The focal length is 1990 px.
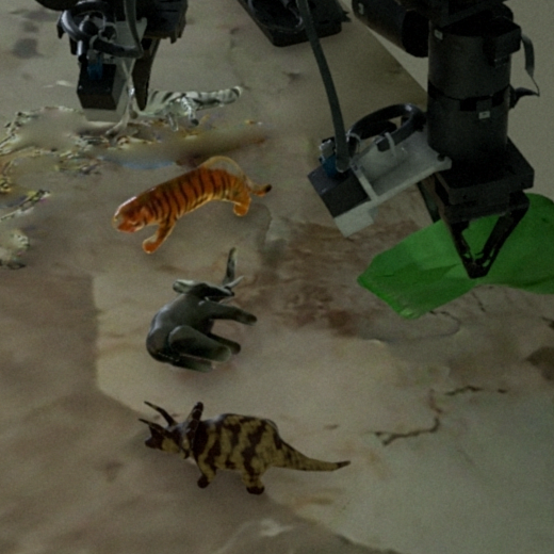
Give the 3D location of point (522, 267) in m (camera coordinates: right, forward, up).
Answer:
(0.178, 1.448, 0.007)

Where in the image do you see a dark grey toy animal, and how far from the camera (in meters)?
[182, 339], 1.446 meters

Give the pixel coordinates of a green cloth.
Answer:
(533, 246)

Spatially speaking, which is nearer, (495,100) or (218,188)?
(495,100)

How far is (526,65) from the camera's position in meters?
1.32

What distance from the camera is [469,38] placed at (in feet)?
4.34

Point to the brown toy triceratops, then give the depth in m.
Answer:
(209, 439), 1.361 m

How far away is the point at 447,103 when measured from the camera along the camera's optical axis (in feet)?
4.46

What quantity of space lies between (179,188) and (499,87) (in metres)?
0.33

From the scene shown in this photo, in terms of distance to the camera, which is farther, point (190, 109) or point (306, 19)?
point (190, 109)

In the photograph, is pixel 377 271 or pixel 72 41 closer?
pixel 377 271

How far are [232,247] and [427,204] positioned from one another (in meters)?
0.17

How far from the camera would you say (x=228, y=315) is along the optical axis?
1481 mm

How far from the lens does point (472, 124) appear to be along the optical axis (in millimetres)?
1364

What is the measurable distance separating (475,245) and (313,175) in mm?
133

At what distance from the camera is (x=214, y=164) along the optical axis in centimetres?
160.5

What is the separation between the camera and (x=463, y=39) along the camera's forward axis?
1324 mm

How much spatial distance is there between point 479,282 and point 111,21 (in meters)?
0.37

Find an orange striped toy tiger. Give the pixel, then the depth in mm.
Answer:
(225, 179), 1602 mm

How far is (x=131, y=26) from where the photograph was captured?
1.51m

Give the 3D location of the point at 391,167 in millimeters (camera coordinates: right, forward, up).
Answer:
(80, 1395, 77)
